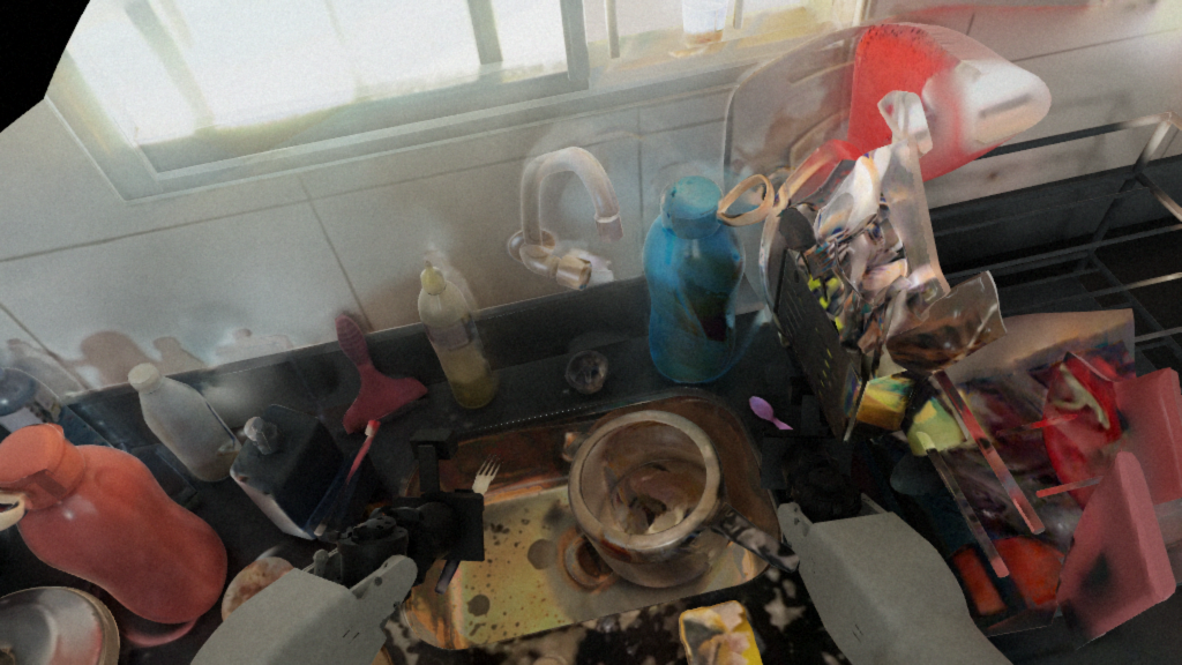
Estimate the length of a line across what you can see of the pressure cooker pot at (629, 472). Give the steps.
True size ≈ 19.7 cm
Opposite edges: (606, 562), (724, 474)
Size in the image = √((724 − 606)² + (562 − 474)²) = 147 px
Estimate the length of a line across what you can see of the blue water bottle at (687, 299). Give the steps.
True size ≈ 11.0 cm
Opposite edges: (649, 295), (735, 306)
Size in the image = √((735 − 649)² + (306 − 295)²) = 87 px
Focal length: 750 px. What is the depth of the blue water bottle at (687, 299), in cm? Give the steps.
Distance from the camera = focal length × true size / size in the image = 750 × 11.0 / 87 = 94.8 cm
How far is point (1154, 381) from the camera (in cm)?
66.3
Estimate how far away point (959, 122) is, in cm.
66.9
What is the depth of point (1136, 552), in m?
0.608
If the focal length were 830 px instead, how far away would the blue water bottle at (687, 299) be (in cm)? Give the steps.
Distance from the camera = focal length × true size / size in the image = 830 × 11.0 / 87 = 104.9 cm
